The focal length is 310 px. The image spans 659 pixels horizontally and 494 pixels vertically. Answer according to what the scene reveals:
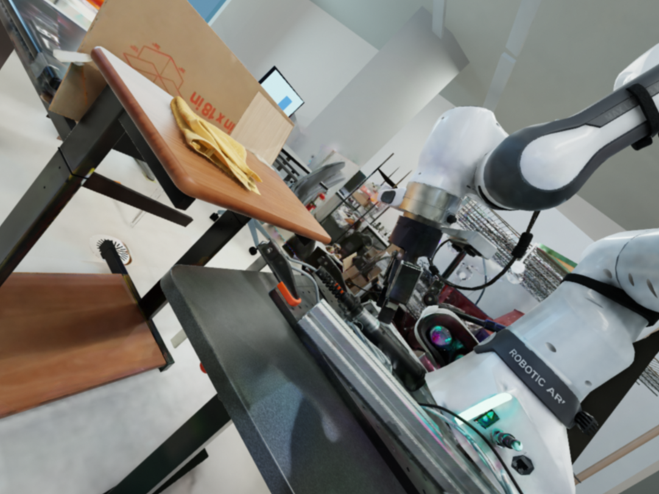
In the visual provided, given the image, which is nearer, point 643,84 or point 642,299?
point 643,84

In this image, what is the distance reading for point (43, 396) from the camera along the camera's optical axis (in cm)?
68.0

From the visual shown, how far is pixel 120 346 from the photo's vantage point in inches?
36.07

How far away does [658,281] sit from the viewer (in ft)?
1.190

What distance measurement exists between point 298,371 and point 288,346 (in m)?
0.034

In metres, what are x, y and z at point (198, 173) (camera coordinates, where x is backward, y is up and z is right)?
(-0.412, 0.103, -0.184)

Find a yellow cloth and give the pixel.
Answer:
(218, 145)

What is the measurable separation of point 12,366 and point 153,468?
0.427 m

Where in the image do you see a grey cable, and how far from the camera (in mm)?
[503, 482], 339 mm

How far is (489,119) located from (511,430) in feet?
1.351

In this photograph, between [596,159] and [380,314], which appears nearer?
[596,159]

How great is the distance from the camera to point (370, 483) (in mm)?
307

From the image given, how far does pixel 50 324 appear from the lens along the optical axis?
796mm

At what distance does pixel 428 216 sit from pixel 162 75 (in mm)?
594

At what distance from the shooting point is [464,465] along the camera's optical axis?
38.5 centimetres

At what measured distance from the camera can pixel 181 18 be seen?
0.566 meters

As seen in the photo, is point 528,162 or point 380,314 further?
point 380,314

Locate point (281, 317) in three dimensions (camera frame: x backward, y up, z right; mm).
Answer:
(-406, -92, -67)

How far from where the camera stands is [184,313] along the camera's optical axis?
275 millimetres
